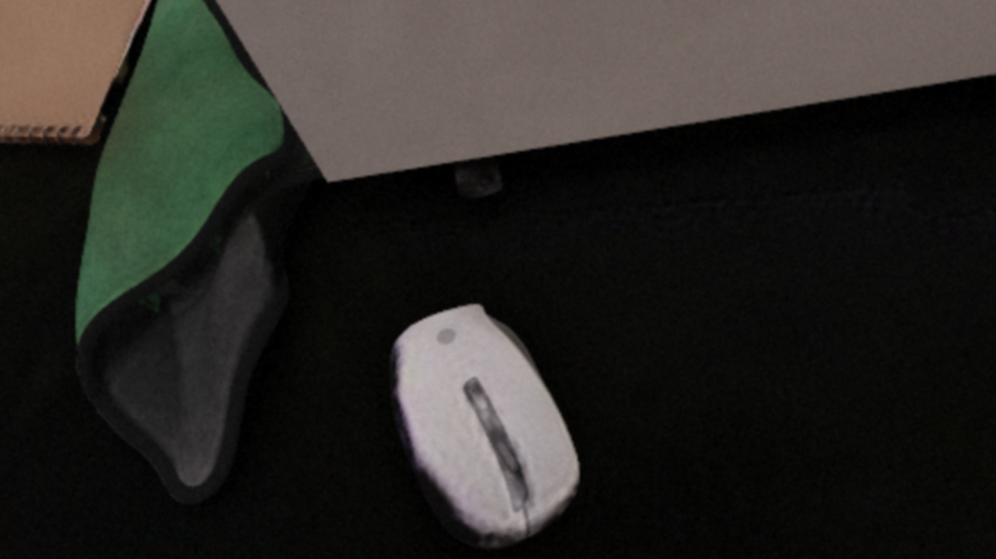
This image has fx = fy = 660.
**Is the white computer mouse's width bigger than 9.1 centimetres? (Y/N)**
N

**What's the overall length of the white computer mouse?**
9.4 centimetres

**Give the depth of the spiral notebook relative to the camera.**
39.3 centimetres

